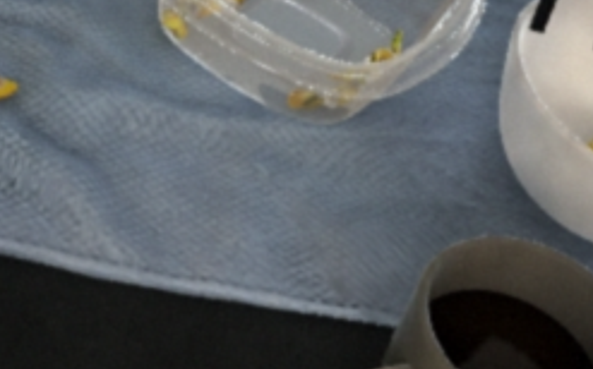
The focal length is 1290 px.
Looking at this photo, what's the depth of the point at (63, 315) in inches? 22 in.
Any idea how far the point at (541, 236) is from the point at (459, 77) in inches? 5 in.
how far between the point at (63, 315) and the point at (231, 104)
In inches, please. 7 in.
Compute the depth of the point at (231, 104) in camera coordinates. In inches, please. 26 in.
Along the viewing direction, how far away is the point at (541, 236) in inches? 26 in.
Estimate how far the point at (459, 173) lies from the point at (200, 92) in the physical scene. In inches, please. 6 in.
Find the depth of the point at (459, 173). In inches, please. 27 in.
